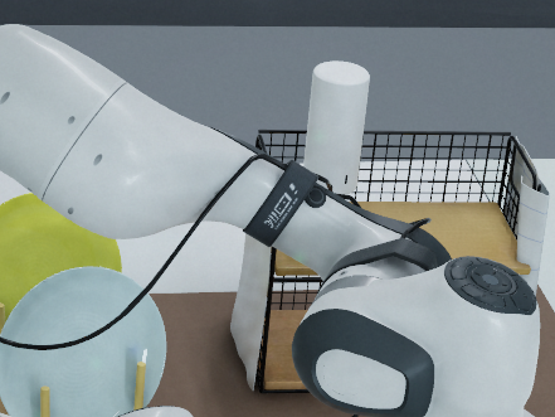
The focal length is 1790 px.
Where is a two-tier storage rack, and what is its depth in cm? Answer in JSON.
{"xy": [467, 234], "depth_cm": 200.0}
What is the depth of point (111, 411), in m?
1.836
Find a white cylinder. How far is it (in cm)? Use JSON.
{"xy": [325, 116], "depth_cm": 185.8}
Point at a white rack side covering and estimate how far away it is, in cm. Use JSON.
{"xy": [244, 306], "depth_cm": 203.5}
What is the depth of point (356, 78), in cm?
184.8
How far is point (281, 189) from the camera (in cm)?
140.2
